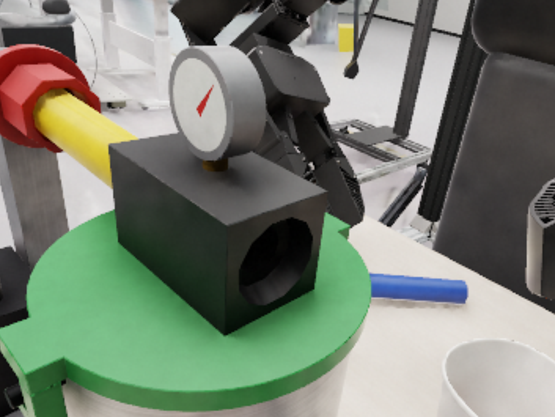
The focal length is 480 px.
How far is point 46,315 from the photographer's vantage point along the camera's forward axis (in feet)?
0.484

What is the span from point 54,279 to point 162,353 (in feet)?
0.165

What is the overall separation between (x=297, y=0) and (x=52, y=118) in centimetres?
24.0

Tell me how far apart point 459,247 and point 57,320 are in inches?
20.67

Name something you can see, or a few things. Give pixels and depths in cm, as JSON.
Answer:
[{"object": "blue pipe", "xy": [392, 284], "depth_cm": 42.5}, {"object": "lid", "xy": [255, 293], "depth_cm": 15.3}]

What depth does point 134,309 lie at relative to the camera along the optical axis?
5.99 inches

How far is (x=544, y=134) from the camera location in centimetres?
47.2

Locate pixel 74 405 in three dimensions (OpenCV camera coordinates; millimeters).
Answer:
(-60, 60, 151)

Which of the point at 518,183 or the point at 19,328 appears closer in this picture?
the point at 19,328

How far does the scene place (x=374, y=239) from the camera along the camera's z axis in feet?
1.750

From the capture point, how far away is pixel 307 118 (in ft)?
1.366

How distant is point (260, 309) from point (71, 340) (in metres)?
0.052

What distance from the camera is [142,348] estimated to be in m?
0.137

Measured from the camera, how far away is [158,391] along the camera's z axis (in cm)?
12.5

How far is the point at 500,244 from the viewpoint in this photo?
0.537m

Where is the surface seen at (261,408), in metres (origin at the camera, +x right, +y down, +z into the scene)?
(-0.004, 0.058, 0.138)
